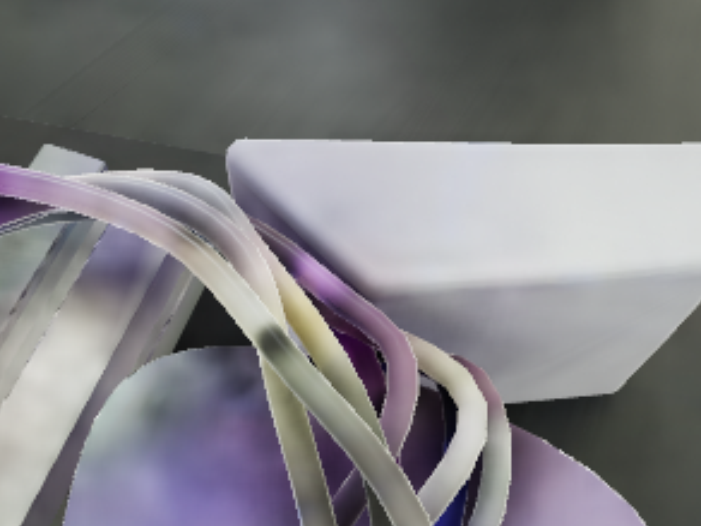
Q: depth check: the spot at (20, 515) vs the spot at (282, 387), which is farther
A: the spot at (20, 515)
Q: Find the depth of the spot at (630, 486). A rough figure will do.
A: approximately 26 cm
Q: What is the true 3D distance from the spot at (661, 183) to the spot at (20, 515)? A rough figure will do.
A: approximately 14 cm
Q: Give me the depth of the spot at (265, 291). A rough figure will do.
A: approximately 17 cm
